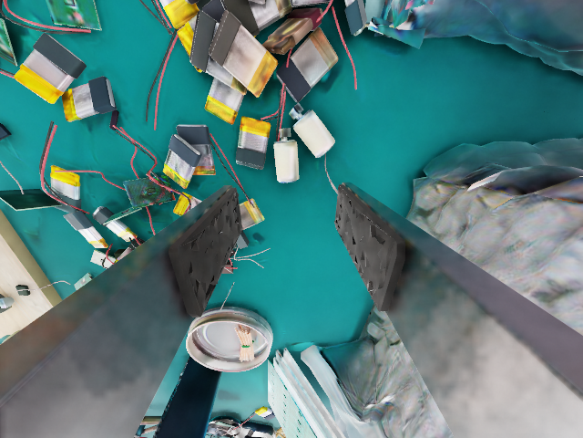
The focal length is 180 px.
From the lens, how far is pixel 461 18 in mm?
95

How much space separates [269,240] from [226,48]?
126 mm

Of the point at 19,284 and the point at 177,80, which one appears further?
the point at 19,284

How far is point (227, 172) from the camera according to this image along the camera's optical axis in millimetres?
137

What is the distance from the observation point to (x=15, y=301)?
0.172 meters

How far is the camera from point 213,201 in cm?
6.6

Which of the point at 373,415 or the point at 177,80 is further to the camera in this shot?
the point at 373,415

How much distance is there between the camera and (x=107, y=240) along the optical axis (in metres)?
0.158

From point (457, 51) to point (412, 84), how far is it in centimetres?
2.8

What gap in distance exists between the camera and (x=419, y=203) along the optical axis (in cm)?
14.4

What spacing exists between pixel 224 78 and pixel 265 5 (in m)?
0.039

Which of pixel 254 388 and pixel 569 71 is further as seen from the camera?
pixel 254 388

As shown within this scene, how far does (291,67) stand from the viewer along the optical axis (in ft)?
0.347

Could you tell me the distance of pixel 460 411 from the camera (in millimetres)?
28

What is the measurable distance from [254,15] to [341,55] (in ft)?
0.169

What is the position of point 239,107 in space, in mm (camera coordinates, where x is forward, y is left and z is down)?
(117, 33, -71)

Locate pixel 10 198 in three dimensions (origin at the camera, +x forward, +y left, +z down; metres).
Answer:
(0.118, 0.180, -0.013)
